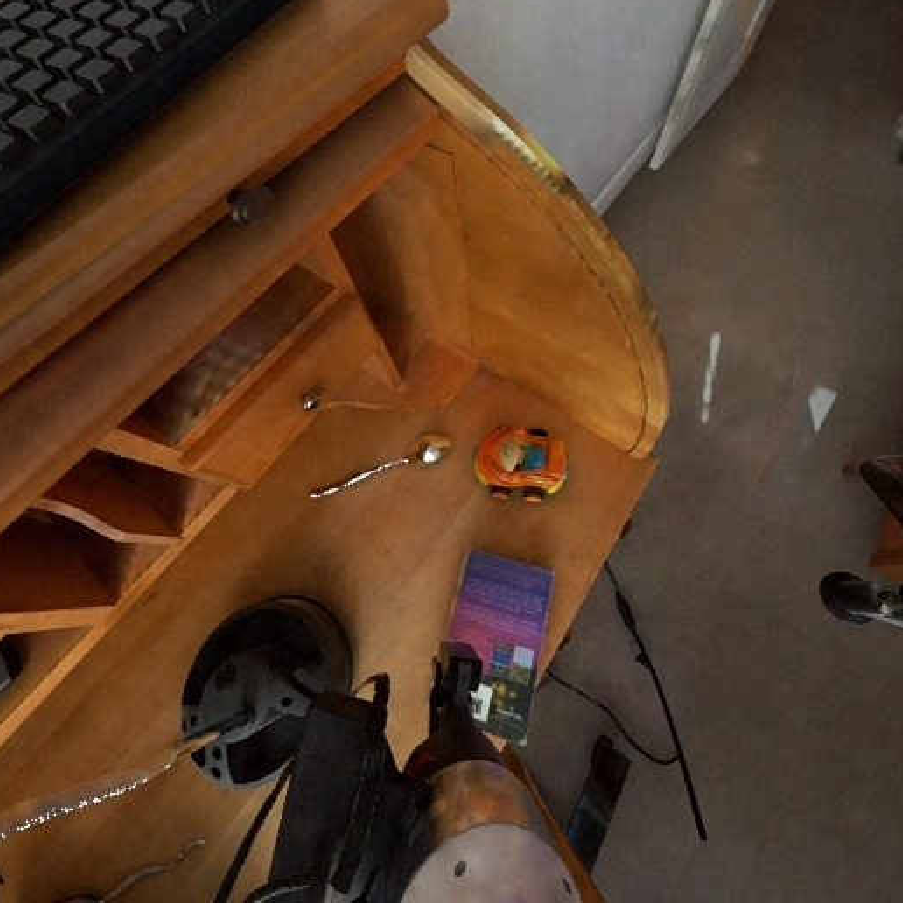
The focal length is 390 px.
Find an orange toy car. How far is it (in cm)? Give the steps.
Location: (531, 466)
Edges: (474, 460), (566, 466)
Size in the image = √((566 − 474)² + (466 − 460)²) = 92 px
Physical size ≈ 11.6 cm
Depth = focal length × physical size ÷ size in the image = 390 × 11.6 ÷ 92 = 49.2 cm
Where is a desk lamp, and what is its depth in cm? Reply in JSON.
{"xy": [284, 671], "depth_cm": 39.4}
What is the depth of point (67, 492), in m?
0.310
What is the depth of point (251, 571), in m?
0.506
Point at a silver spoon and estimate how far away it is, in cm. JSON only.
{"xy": [433, 443], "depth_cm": 53.7}
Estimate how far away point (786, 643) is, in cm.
103.1
